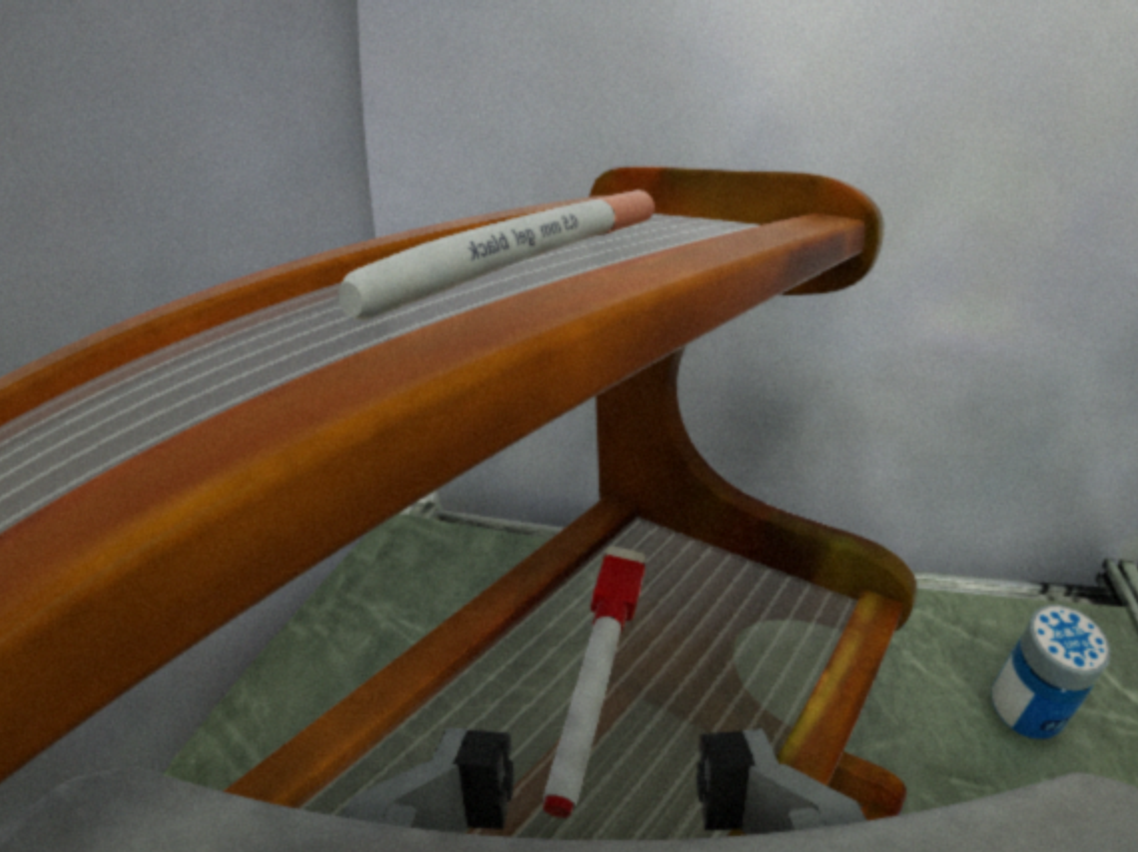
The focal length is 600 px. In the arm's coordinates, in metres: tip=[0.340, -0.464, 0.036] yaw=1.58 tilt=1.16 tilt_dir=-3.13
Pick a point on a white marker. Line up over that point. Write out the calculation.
White marker: at (579, 727)
Going straight down, the gripper lands at: (608, 819)
Gap right in the picture ≈ -0.008 m
Gap up in the picture ≈ 0.027 m
Picture right, in the arm's axes = (cos(yaw), sin(yaw)) = (cos(1.58), sin(1.58)) = (-0.009, 1.000)
Picture up, in the arm's axes = (-sin(yaw), cos(yaw)) = (-1.000, -0.009)
Move = gap right × picture right + gap up × picture up = -0.008 × (-0.009, 1.000) + 0.027 × (-1.000, -0.009) = (-0.027, -0.008) m
Goal = tip + move = (0.340, -0.464) + (-0.027, -0.008) = (0.313, -0.472) m
Distance to move = √((-0.027)² + (-0.008)²) = 0.028 m
Lined up already (within 0.02 m)? 0.028 ≥ 0.02, so no
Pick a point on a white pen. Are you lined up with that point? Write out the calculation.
White pen: at (552, 234)
Going straight down, the gripper lands at: (608, 819)
Gap right in the picture ≈ -0.009 m
Gap up in the picture ≈ 0.061 m
Picture right, in the arm's axes = (cos(yaw), sin(yaw)) = (cos(1.58), sin(1.58)) = (-0.009, 1.000)
Picture up, in the arm's axes = (-sin(yaw), cos(yaw)) = (-1.000, -0.009)
Move = gap right × picture right + gap up × picture up = -0.009 × (-0.009, 1.000) + 0.061 × (-1.000, -0.009) = (-0.061, -0.010) m
Goal = tip + move = (0.340, -0.464) + (-0.061, -0.010) = (0.279, -0.474) m
Distance to move = √((-0.061)² + (-0.010)²) = 0.062 m
Lined up (within 0.02 m)? 0.062 ≥ 0.02, so no
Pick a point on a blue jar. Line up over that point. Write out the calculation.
Blue jar: at (1033, 711)
Going straight down, the gripper lands at: (608, 819)
Gap right in the picture ≈ 0.269 m
Gap up in the picture ≈ 0.100 m
Picture right, in the arm's axes = (cos(yaw), sin(yaw)) = (cos(1.58), sin(1.58)) = (-0.009, 1.000)
Picture up, in the arm's axes = (-sin(yaw), cos(yaw)) = (-1.000, -0.009)
Move = gap right × picture right + gap up × picture up = 0.269 × (-0.009, 1.000) + 0.100 × (-1.000, -0.009) = (-0.102, 0.268) m
Goal = tip + move = (0.340, -0.464) + (-0.102, 0.268) = (0.238, -0.196) m
Distance to move = √((-0.102)² + 0.268²) = 0.287 m
Lined up already (within 0.02 m)? 0.287 ≥ 0.02, so no
